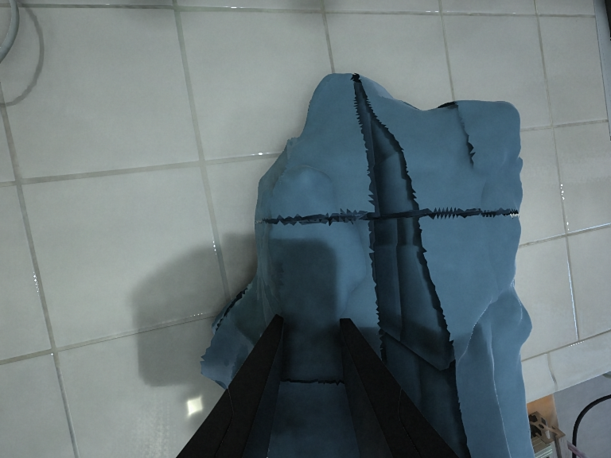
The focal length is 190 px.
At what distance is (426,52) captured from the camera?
166 millimetres

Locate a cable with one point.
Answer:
[3,52]

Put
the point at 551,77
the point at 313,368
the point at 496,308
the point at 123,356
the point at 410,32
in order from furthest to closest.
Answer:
1. the point at 551,77
2. the point at 410,32
3. the point at 123,356
4. the point at 496,308
5. the point at 313,368

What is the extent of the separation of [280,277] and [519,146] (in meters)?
0.151

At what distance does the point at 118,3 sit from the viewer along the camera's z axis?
0.128 metres

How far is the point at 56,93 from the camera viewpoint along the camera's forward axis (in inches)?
4.81

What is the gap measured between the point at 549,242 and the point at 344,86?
0.840 feet

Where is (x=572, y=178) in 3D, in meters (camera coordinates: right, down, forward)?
(0.277, -0.052, 0.194)

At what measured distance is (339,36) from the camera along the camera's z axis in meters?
0.153

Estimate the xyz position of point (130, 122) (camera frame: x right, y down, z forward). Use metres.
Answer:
(-0.121, -0.074, 0.129)

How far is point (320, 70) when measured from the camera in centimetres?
15.1

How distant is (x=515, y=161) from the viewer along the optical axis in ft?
0.359

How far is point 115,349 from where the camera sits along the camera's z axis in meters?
0.128

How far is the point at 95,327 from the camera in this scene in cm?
12.6

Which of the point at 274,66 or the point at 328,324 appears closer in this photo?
the point at 328,324

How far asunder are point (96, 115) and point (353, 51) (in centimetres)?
19.7

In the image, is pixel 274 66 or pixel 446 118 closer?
pixel 446 118

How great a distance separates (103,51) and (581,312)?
0.481 metres
